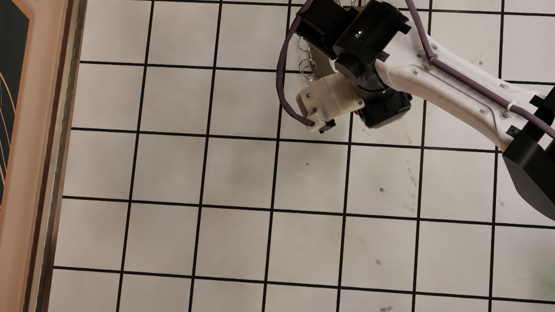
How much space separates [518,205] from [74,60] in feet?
2.214

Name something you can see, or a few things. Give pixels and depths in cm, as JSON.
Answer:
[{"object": "grey brown ring", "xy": [319, 62], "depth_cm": 160.1}]

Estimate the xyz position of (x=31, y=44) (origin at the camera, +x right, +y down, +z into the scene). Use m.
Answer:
(-0.338, -0.154, 1.565)

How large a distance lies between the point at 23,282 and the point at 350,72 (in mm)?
633

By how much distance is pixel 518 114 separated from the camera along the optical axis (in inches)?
43.77

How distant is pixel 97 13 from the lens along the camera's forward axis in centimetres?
166.1

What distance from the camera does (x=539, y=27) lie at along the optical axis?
1.581 meters

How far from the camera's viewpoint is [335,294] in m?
1.528

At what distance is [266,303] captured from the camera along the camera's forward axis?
5.038 ft

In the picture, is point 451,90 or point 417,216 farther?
point 417,216

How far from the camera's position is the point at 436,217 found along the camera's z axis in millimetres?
1536

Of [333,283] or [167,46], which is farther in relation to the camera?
[167,46]

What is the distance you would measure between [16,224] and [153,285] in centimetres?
20.4

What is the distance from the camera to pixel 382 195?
5.090 feet

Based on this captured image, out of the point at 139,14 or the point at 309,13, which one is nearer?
the point at 309,13

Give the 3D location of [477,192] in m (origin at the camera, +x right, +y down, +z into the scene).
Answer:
(0.270, 0.049, 1.538)

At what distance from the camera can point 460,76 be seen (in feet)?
3.752

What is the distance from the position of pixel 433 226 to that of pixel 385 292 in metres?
0.110
